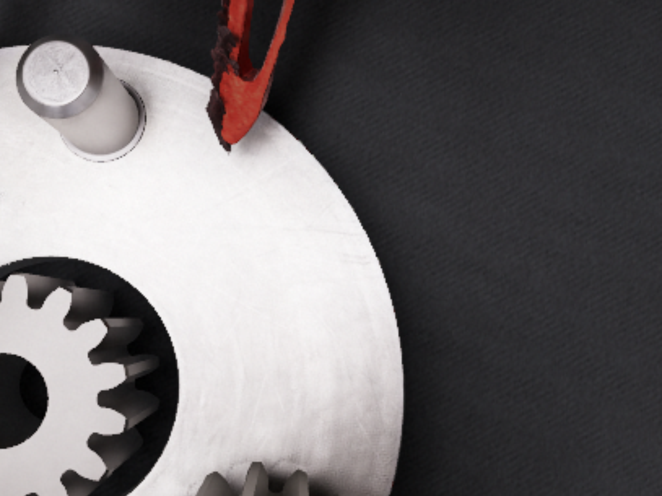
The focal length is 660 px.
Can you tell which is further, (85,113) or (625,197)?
(625,197)

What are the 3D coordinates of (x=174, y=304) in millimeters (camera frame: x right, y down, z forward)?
(-30, 11, 126)

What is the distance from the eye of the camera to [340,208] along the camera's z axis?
0.130 metres

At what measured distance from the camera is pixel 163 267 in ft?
0.415

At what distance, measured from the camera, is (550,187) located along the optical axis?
141 mm

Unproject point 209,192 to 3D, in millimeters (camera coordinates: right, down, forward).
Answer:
(-24, -11, 129)

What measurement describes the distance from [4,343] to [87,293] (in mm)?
16

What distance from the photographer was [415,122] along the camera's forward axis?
0.461 ft

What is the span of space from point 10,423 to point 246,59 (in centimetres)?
8.0

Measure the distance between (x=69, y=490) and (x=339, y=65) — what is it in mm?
97

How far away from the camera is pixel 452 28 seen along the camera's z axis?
14.3 centimetres

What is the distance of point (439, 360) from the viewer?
0.136 metres

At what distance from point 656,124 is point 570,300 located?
1.65 inches

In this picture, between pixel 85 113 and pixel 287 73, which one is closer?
pixel 85 113

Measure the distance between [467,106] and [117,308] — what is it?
85mm

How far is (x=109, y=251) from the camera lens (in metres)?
0.126

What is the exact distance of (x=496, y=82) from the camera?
0.468 ft

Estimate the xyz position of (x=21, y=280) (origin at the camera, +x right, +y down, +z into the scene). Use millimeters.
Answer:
(-52, 5, 108)

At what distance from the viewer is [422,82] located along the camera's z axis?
0.465 ft

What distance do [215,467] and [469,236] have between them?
0.226ft
